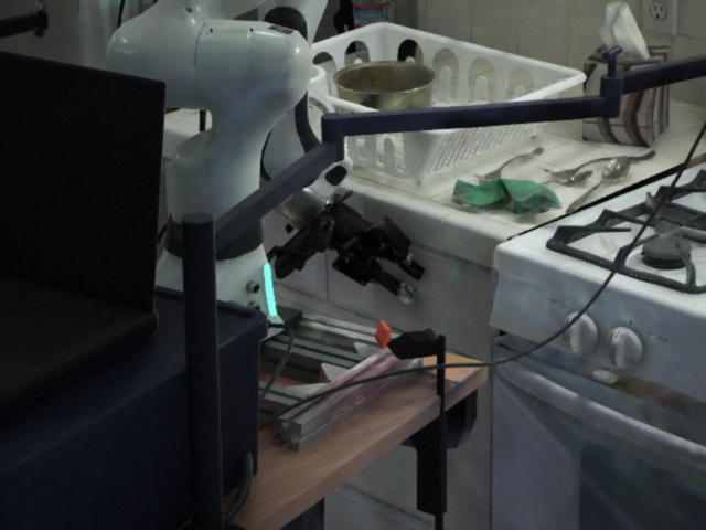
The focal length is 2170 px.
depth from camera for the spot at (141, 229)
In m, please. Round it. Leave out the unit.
2.3
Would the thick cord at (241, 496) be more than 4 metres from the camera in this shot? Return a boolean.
false
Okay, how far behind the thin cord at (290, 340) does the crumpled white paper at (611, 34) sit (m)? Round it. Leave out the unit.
0.7
